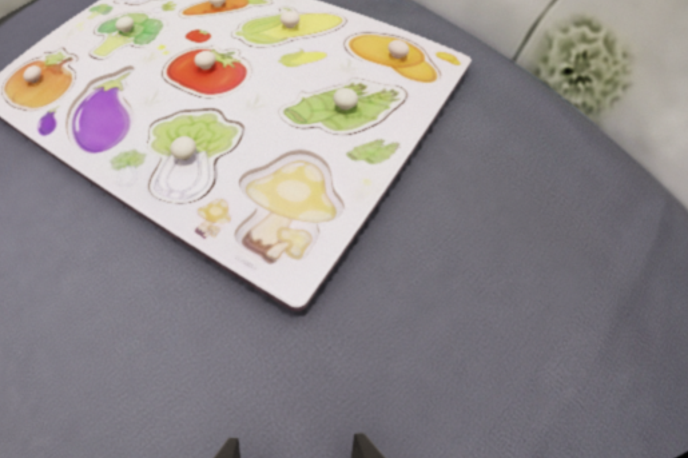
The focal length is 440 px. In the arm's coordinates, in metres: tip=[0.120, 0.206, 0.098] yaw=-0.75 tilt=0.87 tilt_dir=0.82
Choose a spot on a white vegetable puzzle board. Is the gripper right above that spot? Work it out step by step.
White vegetable puzzle board: at (285, 223)
Going straight down, the gripper lands at: (293, 455)
Gap right in the picture ≈ -0.003 m
Gap up in the picture ≈ 0.105 m
Picture right, in the arm's axes = (cos(yaw), sin(yaw)) = (cos(-0.75), sin(-0.75)) = (0.732, -0.682)
Picture up, in the arm's axes = (-sin(yaw), cos(yaw)) = (0.682, 0.732)
Move = gap right × picture right + gap up × picture up = -0.003 × (0.732, -0.682) + 0.105 × (0.682, 0.732) = (0.069, 0.079) m
New position = tip + move = (0.120, 0.206) + (0.069, 0.079) = (0.189, 0.285) m
Length of the move = √(0.069² + 0.079²) = 0.105 m
Lined up (within 0.02 m)? 0.105 ≥ 0.02, so no
